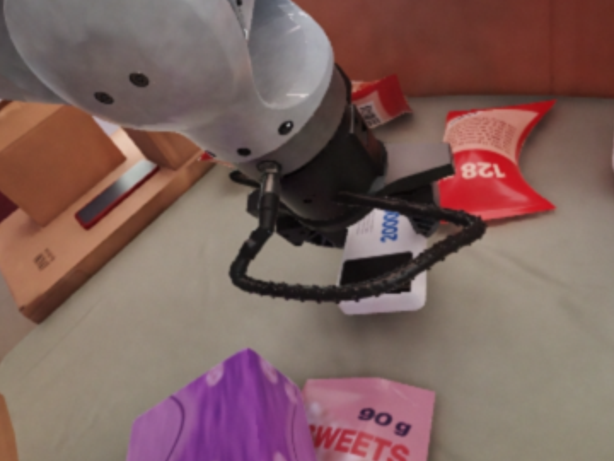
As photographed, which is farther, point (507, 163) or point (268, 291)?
point (507, 163)

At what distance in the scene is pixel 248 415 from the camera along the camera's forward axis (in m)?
0.242

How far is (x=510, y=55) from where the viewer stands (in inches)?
18.70

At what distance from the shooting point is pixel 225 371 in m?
0.279

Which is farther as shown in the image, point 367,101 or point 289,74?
point 367,101

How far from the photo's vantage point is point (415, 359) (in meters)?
0.323

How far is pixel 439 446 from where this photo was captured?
0.274 m

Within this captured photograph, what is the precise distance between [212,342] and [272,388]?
0.164m

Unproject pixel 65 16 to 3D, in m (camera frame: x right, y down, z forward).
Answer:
(-0.065, -0.058, 0.109)

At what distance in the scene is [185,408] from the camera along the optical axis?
0.276 metres

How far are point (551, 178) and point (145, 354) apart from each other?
45.4cm

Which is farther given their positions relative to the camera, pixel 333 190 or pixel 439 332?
pixel 439 332

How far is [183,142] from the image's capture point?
67.0 cm

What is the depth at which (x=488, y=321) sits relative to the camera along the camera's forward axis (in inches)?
12.65

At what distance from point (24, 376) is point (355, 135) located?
541 millimetres

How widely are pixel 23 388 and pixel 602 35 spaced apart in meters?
0.748

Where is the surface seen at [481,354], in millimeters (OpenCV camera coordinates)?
(128, 92, 306)
